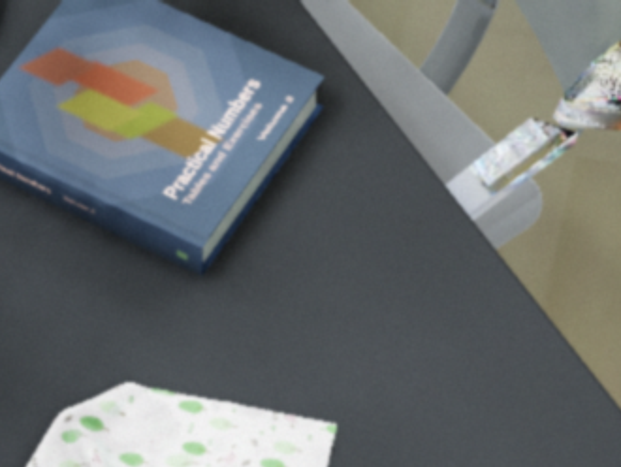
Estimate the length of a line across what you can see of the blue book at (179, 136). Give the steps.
Real size ≈ 24.0 cm
Endpoints: (17, 58), (270, 180)
Size in pixels = √((270 - 17)² + (180 - 58)²) = 281 px
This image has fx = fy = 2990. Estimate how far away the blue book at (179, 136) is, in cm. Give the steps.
Distance = focal length · real size / size in pixels = 2990 · 24.0 / 281 = 255.4 cm
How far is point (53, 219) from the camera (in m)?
2.495
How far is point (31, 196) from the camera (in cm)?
250.8
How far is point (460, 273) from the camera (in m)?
2.478
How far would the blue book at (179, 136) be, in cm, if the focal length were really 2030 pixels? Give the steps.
Distance = focal length · real size / size in pixels = 2030 · 24.0 / 281 = 173.4 cm
